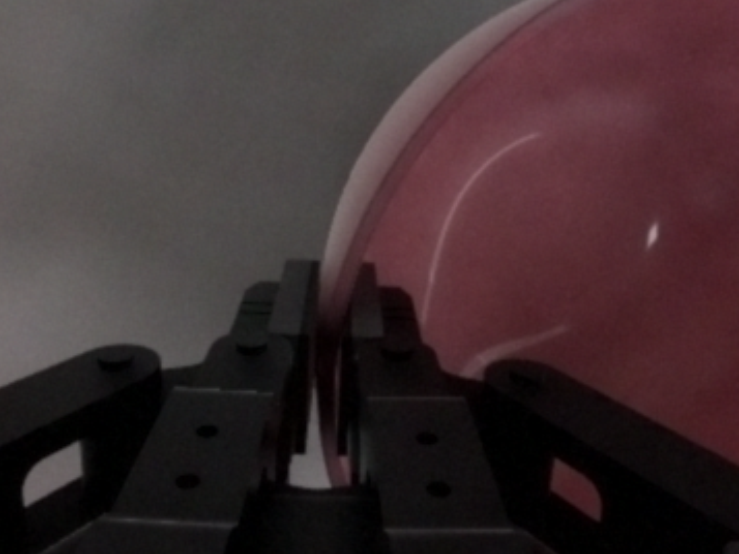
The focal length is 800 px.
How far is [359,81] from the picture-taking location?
0.220 meters

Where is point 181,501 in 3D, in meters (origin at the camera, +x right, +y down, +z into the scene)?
(-0.018, 0.021, 0.076)

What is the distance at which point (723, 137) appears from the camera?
20.4 cm

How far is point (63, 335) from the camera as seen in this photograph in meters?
0.223

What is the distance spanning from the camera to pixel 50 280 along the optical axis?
0.711 feet

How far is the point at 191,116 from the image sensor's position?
0.693 ft

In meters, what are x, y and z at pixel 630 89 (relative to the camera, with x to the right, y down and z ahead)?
(0.065, -0.047, 0.198)

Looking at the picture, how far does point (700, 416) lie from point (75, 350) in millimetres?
174

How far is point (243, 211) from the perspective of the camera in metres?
0.224

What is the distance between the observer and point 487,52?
121mm

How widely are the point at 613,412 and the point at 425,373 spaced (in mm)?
26

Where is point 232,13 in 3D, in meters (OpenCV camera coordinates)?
(-0.035, -0.069, 0.204)

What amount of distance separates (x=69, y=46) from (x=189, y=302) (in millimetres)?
76

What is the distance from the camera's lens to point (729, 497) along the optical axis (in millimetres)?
90

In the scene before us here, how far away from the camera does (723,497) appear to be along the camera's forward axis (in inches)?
3.54
